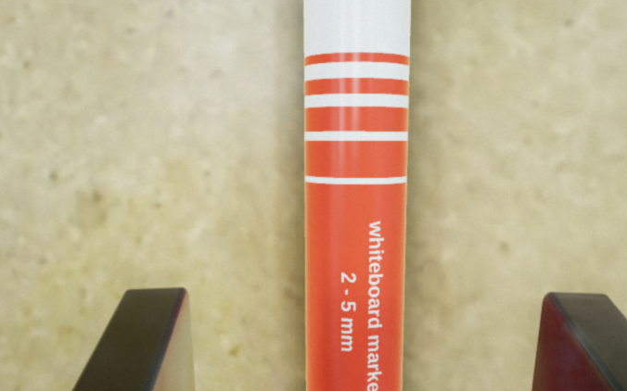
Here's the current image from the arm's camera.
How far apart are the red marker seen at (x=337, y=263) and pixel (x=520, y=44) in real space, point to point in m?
0.054
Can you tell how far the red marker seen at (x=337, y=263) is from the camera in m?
0.112
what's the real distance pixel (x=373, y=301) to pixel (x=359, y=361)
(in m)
0.010
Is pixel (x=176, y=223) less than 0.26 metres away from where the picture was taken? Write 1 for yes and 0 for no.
1
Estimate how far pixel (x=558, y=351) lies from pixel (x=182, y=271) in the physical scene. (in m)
0.075
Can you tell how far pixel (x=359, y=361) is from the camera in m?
0.113
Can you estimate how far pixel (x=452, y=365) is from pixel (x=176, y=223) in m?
0.059
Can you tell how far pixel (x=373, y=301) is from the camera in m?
0.112
